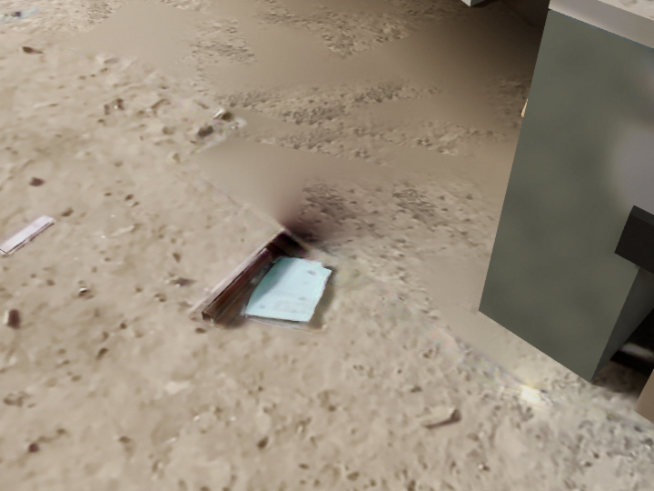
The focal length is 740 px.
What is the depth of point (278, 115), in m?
0.78
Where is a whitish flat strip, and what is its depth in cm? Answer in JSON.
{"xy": [36, 224], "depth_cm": 64.7}
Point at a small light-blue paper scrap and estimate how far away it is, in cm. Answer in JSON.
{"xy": [288, 293], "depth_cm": 58.3}
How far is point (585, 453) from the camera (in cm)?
49.3
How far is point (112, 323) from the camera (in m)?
0.57
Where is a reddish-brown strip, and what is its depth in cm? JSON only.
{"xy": [214, 306], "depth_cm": 57.0}
